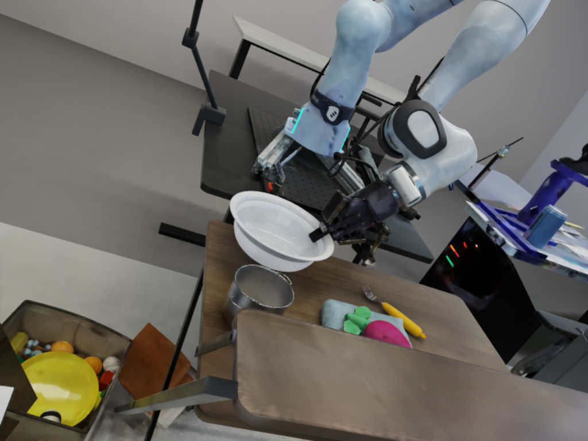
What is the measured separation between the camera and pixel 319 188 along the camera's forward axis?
46.64 inches

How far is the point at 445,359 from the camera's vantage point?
0.61 m

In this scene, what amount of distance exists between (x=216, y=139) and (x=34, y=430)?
74.9cm

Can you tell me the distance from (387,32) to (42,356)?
1.10m

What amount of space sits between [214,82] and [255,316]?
1.31 meters

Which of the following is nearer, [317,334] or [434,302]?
[317,334]

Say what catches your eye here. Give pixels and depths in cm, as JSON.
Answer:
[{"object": "white basin", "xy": [260, 234], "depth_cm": 91.4}, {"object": "blue can", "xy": [534, 236], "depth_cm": 148.6}]

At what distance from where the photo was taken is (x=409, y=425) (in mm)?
478

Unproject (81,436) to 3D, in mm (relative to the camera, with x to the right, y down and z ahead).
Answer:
(-414, 420, 901)

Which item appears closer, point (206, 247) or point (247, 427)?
point (247, 427)

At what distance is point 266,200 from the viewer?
3.021 ft

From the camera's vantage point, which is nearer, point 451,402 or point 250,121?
point 451,402

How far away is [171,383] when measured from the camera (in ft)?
4.14

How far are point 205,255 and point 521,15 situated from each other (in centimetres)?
71.0

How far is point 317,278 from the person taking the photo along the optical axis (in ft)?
2.95

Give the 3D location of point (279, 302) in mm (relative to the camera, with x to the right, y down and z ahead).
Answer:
(-23, 129, 728)

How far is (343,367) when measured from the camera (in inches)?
20.07

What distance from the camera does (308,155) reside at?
53.94 inches
